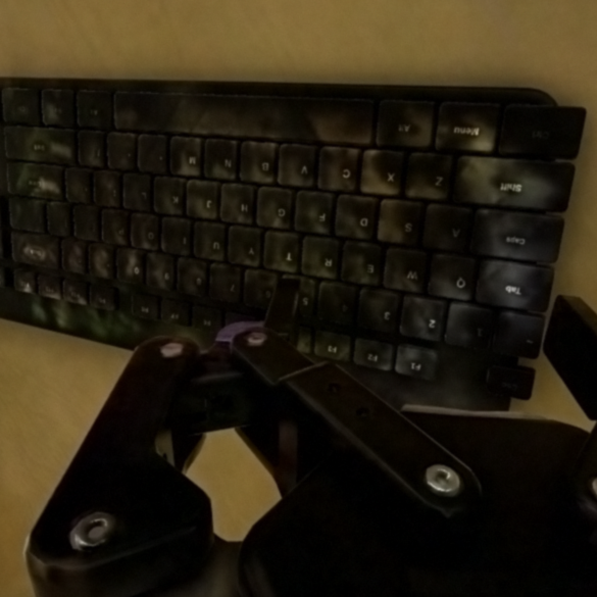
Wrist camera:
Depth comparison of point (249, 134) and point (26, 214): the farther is point (26, 214).
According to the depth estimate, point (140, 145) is 0.241 m from the camera.
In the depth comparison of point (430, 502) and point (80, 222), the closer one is point (430, 502).
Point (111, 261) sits 0.263 m from the camera.
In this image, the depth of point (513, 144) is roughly 0.172 m.
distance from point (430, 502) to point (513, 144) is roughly 0.147 m
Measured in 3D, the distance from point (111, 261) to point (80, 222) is 0.028 m.
